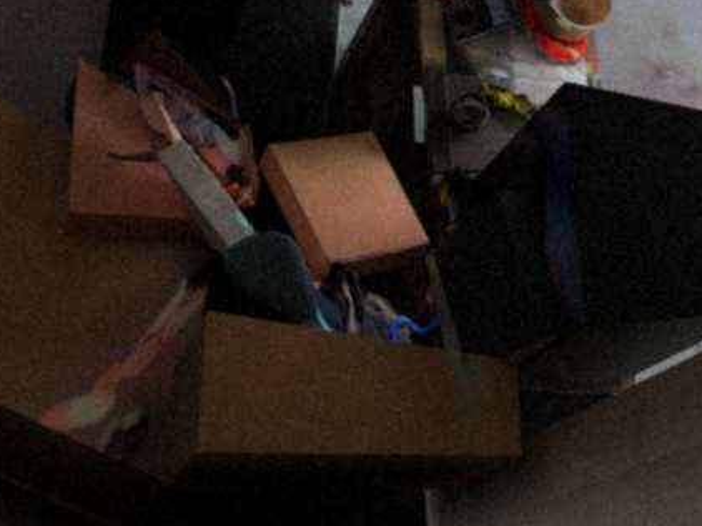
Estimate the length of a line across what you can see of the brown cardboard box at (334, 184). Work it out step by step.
Actual size ≈ 33.7 cm
Opposite edges: (310, 138), (379, 271)
Apparent size = √((379 − 310)² + (271 − 138)²) = 150 px
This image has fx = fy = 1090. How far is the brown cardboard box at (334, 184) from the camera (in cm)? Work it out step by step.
Depth = focal length × actual size / apparent size = 1090 × 33.7 / 150 = 244.9 cm
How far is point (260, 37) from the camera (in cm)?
305.3
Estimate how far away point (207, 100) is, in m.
2.338
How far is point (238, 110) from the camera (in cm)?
296.1
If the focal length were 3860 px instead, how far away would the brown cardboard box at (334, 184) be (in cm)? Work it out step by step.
Depth = focal length × actual size / apparent size = 3860 × 33.7 / 150 = 867.2 cm
